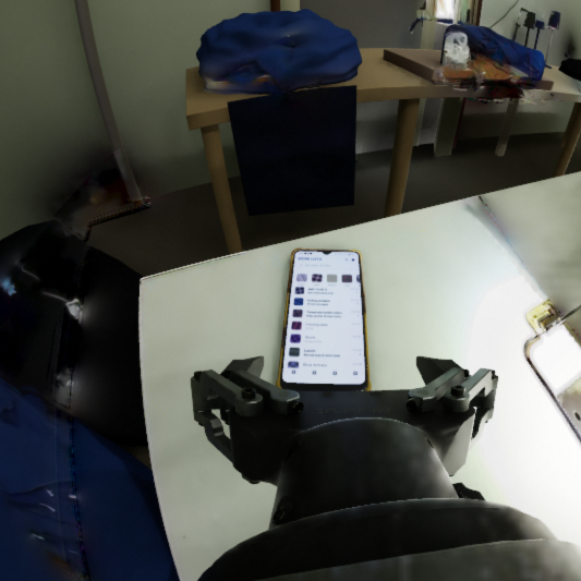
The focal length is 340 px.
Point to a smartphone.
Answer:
(316, 282)

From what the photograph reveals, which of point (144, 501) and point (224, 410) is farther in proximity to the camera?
point (144, 501)

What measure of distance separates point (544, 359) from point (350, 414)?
270 millimetres

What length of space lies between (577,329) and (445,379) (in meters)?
0.288

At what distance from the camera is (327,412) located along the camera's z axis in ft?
0.391

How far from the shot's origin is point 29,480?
0.598 metres

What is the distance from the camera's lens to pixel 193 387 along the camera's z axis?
151 millimetres

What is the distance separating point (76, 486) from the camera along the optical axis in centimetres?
63.5

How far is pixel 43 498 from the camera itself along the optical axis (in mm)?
582

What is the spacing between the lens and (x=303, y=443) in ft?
0.288

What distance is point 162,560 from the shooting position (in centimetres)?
56.2

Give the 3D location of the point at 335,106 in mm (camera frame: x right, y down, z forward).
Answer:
(117, -499, 808)

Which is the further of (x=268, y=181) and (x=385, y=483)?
(x=268, y=181)

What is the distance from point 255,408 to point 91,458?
86.0cm

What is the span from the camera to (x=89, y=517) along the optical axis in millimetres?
597

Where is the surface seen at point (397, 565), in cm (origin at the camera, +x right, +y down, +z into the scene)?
(1.0, 2.9, 2.6)

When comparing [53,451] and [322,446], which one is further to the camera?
[53,451]

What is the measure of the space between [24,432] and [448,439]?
1.026 metres
